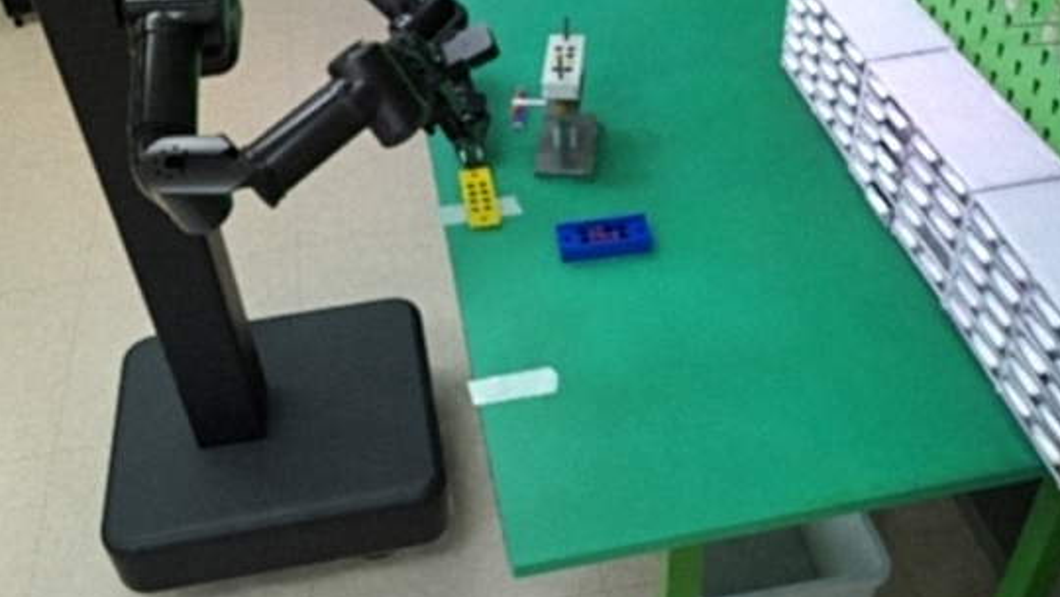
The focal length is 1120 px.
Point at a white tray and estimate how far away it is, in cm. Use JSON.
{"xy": [550, 77], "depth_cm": 186.8}
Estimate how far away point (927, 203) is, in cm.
166.0
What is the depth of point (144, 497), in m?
2.218
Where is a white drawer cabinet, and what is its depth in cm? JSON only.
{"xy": [825, 22], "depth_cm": 191.1}
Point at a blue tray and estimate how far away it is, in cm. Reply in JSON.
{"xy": [582, 250], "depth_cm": 178.8}
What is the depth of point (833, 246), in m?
1.783
